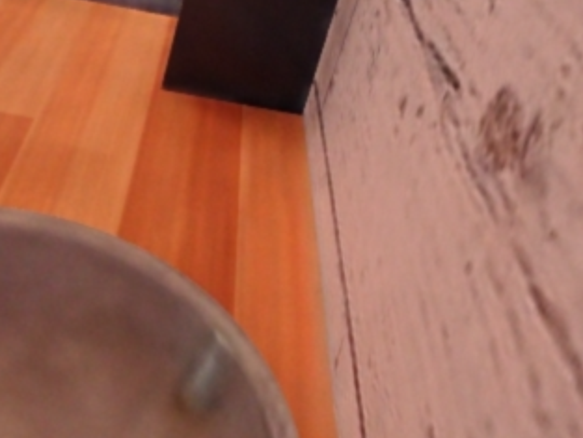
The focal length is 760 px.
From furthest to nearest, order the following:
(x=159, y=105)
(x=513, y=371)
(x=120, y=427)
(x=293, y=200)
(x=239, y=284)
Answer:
(x=159, y=105) > (x=293, y=200) > (x=239, y=284) > (x=120, y=427) > (x=513, y=371)

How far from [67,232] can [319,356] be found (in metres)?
0.06

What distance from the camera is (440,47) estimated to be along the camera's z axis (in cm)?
13.2

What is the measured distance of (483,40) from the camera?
115 millimetres

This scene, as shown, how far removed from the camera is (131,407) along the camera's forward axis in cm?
12.9

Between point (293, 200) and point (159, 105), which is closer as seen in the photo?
point (293, 200)

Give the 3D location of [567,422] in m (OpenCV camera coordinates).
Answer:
(0.026, 0.019, 0.077)

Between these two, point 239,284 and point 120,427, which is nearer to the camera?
point 120,427

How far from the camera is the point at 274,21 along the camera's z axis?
0.23 meters

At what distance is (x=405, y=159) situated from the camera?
0.14 metres

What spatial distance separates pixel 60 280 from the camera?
132 mm

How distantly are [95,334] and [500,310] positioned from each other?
7.1cm

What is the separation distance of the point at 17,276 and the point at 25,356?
1.4 centimetres

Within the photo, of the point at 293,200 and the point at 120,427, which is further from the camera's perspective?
the point at 293,200

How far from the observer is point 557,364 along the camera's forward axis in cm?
8.1

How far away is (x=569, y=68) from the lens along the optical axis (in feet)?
0.29

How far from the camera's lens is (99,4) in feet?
0.91

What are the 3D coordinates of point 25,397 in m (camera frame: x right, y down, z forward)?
(-0.047, 0.032, 0.131)

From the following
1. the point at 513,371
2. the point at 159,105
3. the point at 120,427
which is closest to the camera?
the point at 513,371

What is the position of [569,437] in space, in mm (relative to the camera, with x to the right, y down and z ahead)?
(26, 21, 77)

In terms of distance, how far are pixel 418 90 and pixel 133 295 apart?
6.3cm

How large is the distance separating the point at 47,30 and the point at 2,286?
0.14m
